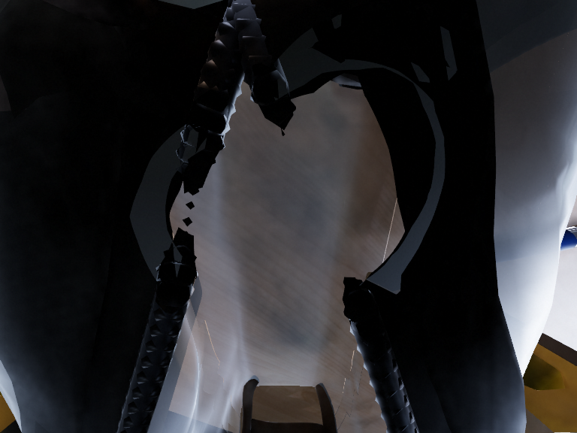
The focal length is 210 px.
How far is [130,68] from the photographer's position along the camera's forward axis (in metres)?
0.01

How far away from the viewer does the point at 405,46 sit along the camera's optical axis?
13 millimetres

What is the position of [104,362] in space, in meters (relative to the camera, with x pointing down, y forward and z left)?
(0.011, 0.016, 0.014)

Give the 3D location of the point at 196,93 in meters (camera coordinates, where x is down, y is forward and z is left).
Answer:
(-0.009, 0.015, 0.006)

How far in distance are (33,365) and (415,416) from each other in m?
0.03

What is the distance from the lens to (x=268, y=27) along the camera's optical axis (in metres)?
0.01

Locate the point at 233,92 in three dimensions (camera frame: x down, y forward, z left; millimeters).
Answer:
(-9, 16, 4)

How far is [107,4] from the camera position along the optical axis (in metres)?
0.01

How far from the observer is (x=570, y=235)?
0.11m

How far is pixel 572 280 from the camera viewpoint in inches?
5.30

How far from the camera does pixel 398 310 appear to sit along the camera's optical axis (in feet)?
0.05

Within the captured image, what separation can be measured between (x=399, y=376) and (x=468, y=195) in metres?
0.01

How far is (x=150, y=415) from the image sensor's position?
0.66 inches

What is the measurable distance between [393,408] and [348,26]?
0.088 ft

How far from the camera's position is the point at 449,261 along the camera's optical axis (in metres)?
0.01
